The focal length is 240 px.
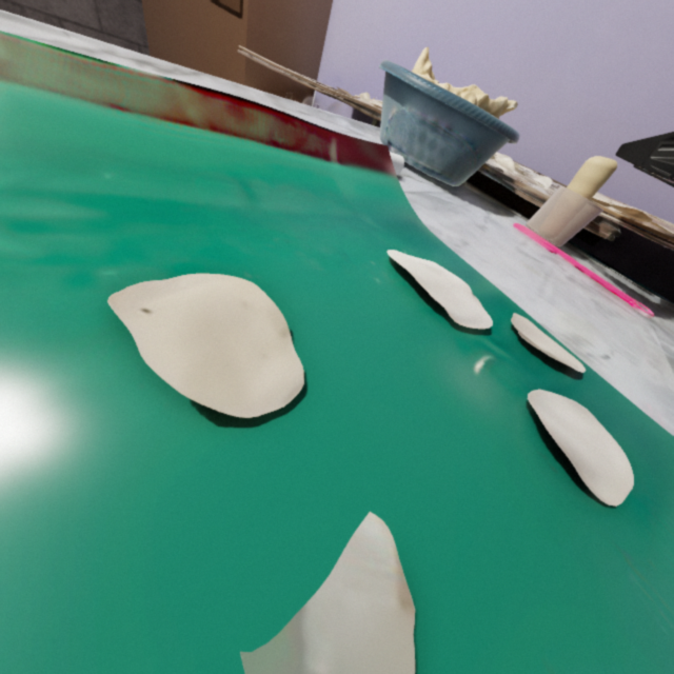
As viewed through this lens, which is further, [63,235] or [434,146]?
[434,146]

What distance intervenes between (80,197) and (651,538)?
0.797 ft

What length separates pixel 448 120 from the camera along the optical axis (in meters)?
0.300

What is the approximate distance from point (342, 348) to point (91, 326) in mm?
74

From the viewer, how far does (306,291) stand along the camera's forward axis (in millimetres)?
105

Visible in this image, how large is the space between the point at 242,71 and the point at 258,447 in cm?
151.0

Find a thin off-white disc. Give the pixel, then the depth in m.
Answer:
(242, 362), 0.067 m

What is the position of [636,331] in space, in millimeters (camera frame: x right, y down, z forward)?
(295, -6, 238)

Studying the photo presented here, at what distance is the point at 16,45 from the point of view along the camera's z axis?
10.1 cm

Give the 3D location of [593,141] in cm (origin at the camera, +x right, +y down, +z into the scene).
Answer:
(75.0, -57.1, 70.8)

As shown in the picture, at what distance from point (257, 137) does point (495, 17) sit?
3.844ft

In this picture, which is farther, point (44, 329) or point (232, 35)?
point (232, 35)

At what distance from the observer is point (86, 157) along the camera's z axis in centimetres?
10.4

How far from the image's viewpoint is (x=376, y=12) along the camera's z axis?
3.079ft

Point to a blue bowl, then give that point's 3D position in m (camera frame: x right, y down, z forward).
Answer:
[452,130], at (0.146, -0.263, 0.307)

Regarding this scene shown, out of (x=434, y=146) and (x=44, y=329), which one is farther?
(x=434, y=146)

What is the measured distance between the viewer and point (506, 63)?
0.765m

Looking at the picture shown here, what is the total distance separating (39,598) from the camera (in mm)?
37

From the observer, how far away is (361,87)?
1075 mm
